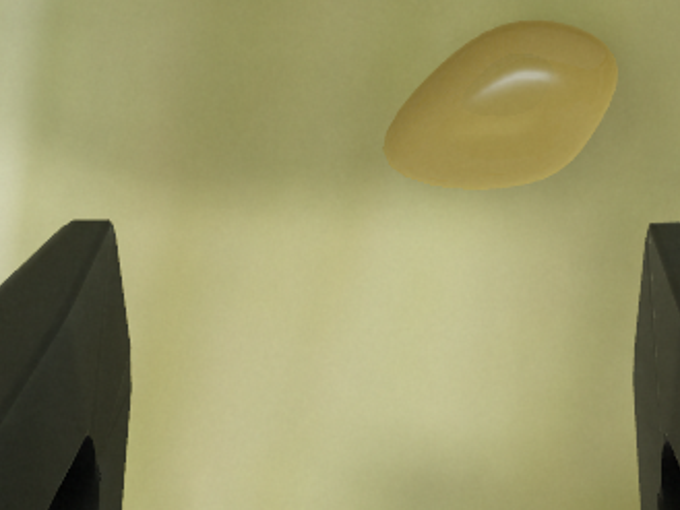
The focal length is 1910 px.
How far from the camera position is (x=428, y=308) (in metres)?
0.182

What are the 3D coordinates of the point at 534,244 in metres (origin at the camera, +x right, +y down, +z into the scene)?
(0.018, -0.001, 0.176)

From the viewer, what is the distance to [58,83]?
170mm

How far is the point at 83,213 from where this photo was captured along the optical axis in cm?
17.9

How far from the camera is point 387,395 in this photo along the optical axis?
0.190 m

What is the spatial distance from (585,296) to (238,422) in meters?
0.039

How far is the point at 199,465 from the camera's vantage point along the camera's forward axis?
198mm

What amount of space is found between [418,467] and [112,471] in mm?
74

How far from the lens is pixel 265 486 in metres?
0.199

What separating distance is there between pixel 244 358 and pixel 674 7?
0.057 meters

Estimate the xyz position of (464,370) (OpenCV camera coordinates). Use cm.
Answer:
(1.2, 1.1, 18.7)

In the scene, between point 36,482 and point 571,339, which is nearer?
point 36,482

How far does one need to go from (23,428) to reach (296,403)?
3.62 inches

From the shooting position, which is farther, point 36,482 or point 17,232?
point 17,232

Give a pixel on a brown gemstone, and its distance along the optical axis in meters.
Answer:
(526,129), 0.160 meters

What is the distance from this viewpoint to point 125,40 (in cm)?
16.7

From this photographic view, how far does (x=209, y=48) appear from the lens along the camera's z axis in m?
0.166
